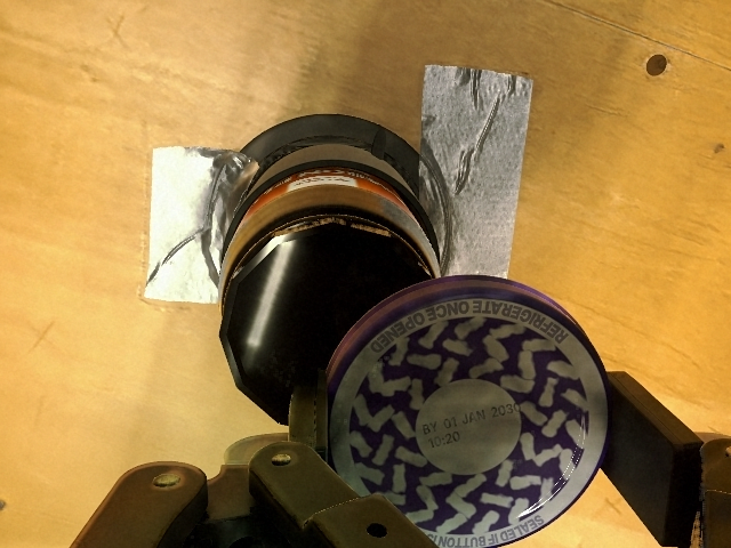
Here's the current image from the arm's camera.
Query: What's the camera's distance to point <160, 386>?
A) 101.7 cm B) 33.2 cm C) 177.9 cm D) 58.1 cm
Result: B)
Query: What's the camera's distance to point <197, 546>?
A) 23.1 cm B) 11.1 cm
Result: B)
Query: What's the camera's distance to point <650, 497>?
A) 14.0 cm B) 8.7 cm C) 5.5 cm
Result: A)
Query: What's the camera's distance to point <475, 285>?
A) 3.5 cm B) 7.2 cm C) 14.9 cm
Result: C)
